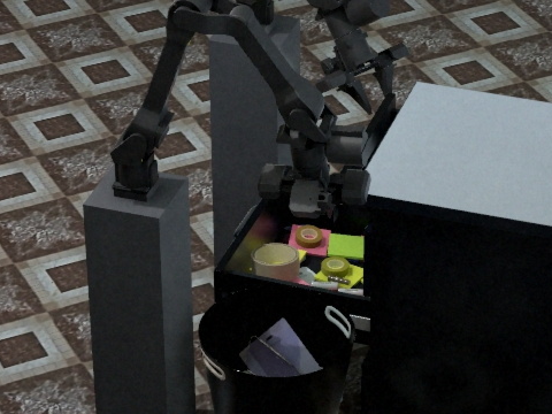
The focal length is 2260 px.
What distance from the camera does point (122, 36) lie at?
552.7cm

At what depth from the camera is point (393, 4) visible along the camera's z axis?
223.47 inches

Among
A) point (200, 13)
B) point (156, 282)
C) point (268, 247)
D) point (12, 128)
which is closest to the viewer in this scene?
point (200, 13)

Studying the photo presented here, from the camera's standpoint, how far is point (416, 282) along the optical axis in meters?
3.96

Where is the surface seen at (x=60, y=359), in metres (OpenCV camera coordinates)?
(-0.420, 0.297, 4.397)

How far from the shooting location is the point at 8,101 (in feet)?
17.24

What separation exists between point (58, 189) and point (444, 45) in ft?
3.64

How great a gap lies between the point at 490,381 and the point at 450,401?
0.10m

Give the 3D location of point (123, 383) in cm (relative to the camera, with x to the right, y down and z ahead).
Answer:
(-27.3, 31.7, 405.1)

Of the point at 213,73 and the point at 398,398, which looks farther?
the point at 213,73

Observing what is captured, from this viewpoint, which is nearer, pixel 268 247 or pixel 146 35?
pixel 268 247

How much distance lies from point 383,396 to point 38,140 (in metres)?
1.32

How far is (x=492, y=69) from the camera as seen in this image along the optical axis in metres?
5.39

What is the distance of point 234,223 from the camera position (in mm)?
4572

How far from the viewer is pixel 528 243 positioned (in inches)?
151.13

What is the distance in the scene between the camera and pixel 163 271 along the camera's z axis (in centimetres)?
390.2

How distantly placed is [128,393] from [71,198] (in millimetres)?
923
